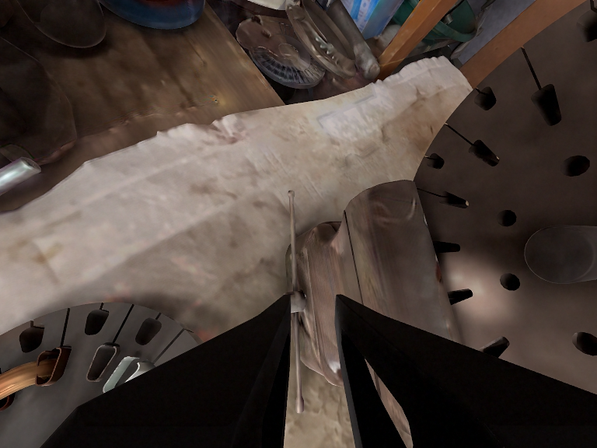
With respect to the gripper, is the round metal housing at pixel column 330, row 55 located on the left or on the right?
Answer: Right.
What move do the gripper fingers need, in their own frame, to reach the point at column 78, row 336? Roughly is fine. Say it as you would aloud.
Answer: Twelve centimetres left, three centimetres down, two centimetres forward.
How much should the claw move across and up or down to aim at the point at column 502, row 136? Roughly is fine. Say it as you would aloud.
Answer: Seven centimetres right, seven centimetres up.
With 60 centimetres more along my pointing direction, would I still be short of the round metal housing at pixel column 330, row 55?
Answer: No.
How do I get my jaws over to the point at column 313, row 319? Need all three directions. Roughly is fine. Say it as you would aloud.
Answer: Zero centimetres right, five centimetres down, six centimetres forward.
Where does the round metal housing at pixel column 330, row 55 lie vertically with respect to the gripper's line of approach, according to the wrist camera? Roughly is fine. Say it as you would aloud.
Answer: Twenty-four centimetres up.
